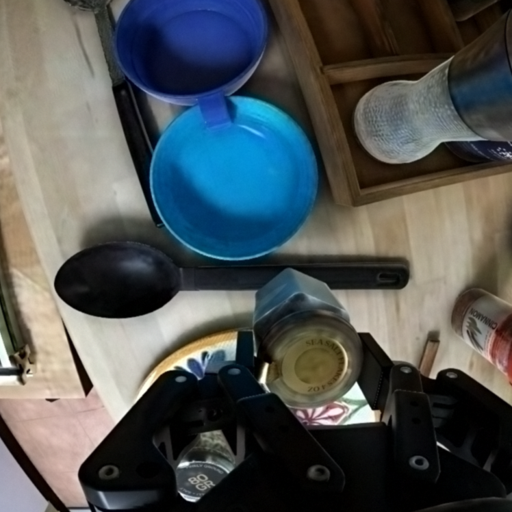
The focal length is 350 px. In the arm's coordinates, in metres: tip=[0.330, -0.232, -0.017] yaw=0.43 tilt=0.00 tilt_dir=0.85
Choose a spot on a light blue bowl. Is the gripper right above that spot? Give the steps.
Light blue bowl: at (272, 192)
Going straight down, the gripper lands at: (288, 310)
Error right in the picture ≈ -0.008 m
Error up in the picture ≈ 0.073 m
Picture right, in the arm's axes = (cos(yaw), sin(yaw)) = (cos(0.43), sin(0.43)) = (0.909, 0.417)
Picture up, in the arm's axes = (-sin(yaw), cos(yaw)) = (-0.417, 0.909)
Move = error right × picture right + error up × picture up = -0.008 × (0.909, 0.417) + 0.073 × (-0.417, 0.909) = (-0.038, 0.063) m
New position = tip + move = (0.330, -0.232) + (-0.038, 0.063) = (0.292, -0.169) m
Length of the move = √((-0.038)² + 0.063²) = 0.074 m
Lined up (within 0.02 m)? 0.074 ≥ 0.02, so no
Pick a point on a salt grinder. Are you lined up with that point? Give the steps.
Salt grinder: at (380, 118)
Going straight down, the gripper lands at: (288, 310)
Error right in the picture ≈ 0.059 m
Error up in the picture ≈ 0.129 m
Picture right, in the arm's axes = (cos(yaw), sin(yaw)) = (cos(0.43), sin(0.43)) = (0.909, 0.417)
Picture up, in the arm's axes = (-sin(yaw), cos(yaw)) = (-0.417, 0.909)
Move = error right × picture right + error up × picture up = 0.059 × (0.909, 0.417) + 0.129 × (-0.417, 0.909) = (0.000, 0.142) m
New position = tip + move = (0.330, -0.232) + (0.000, 0.142) = (0.330, -0.090) m
Length of the move = √(0.000² + 0.142²) = 0.142 m
Lined up (within 0.02 m)? 0.142 ≥ 0.02, so no
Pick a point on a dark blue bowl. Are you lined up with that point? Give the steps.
Dark blue bowl: at (165, 40)
Going straight down, the gripper lands at: (288, 310)
Error right in the picture ≈ -0.097 m
Error up in the picture ≈ 0.203 m
Picture right, in the arm's axes = (cos(yaw), sin(yaw)) = (cos(0.43), sin(0.43)) = (0.909, 0.417)
Picture up, in the arm's axes = (-sin(yaw), cos(yaw)) = (-0.417, 0.909)
Move = error right × picture right + error up × picture up = -0.097 × (0.909, 0.417) + 0.203 × (-0.417, 0.909) = (-0.173, 0.144) m
New position = tip + move = (0.330, -0.232) + (-0.173, 0.144) = (0.157, -0.088) m
Length of the move = √((-0.173)² + 0.144²) = 0.225 m
Lined up (within 0.02 m)? 0.225 ≥ 0.02, so no
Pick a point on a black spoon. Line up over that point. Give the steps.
Black spoon: at (118, 271)
Going straight down, the gripper lands at: (288, 310)
Error right in the picture ≈ -0.136 m
Error up in the picture ≈ 0.006 m
Picture right, in the arm's axes = (cos(yaw), sin(yaw)) = (cos(0.43), sin(0.43)) = (0.909, 0.417)
Picture up, in the arm's axes = (-sin(yaw), cos(yaw)) = (-0.417, 0.909)
Move = error right × picture right + error up × picture up = -0.136 × (0.909, 0.417) + 0.006 × (-0.417, 0.909) = (-0.126, -0.051) m
New position = tip + move = (0.330, -0.232) + (-0.126, -0.051) = (0.204, -0.283) m
Length of the move = √((-0.126)² + (-0.051)²) = 0.136 m
Lined up to begin with (within 0.02 m)? 0.136 ≥ 0.02, so no
